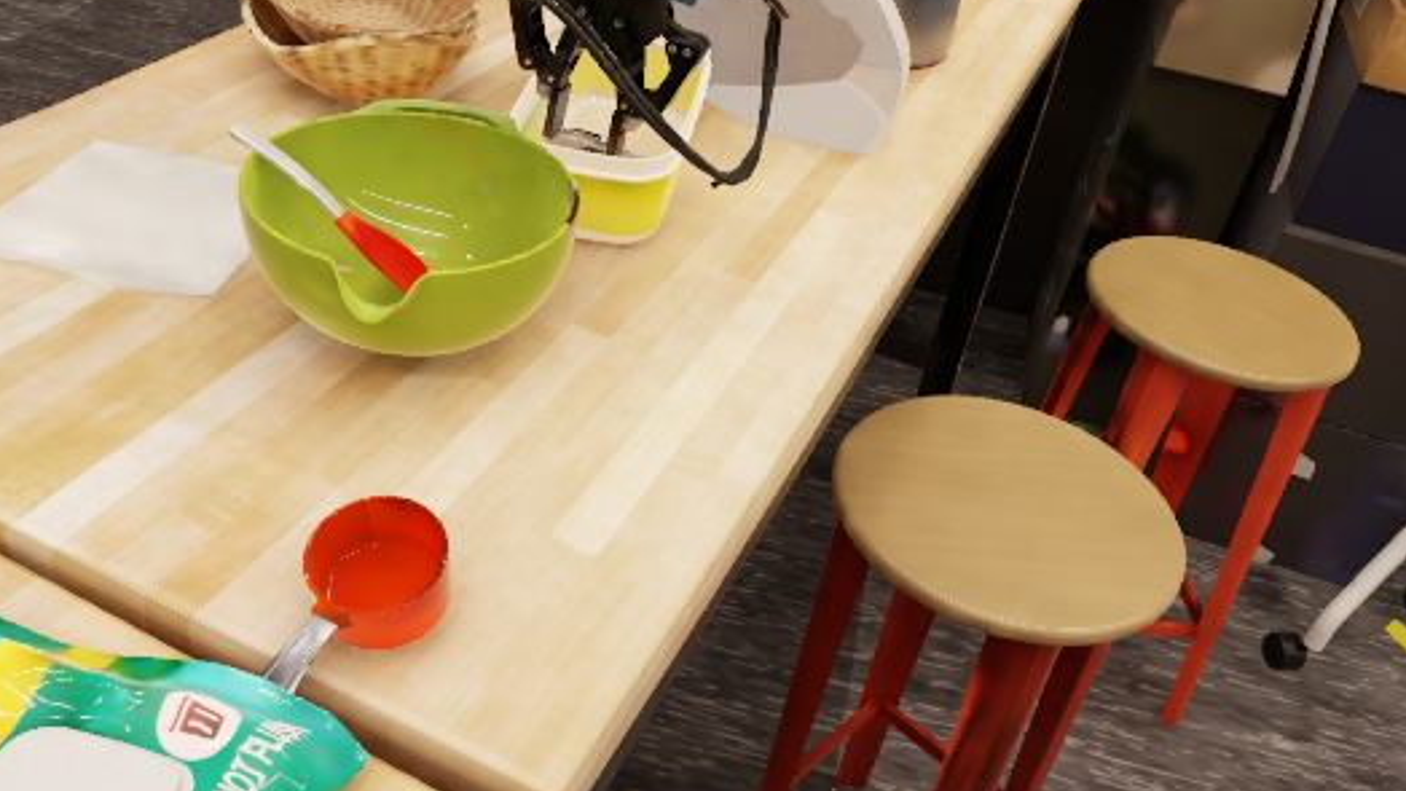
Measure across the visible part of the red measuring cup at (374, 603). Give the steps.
Real size ~ 5.7 cm
Endpoints: (306, 580), (434, 625)
Apparent size = sqrt((434 - 306)**2 + (625 - 580)**2) = 136 px
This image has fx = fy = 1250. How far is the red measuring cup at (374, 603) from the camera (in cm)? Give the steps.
Distance = focal length * real size / apparent size = 1250 * 5.7 / 136 = 52.4 cm
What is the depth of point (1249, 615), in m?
2.072
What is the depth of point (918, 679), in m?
1.862
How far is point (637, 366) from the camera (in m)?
0.741
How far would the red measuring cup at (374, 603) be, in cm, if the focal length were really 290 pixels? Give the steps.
Distance = focal length * real size / apparent size = 290 * 5.7 / 136 = 12.2 cm
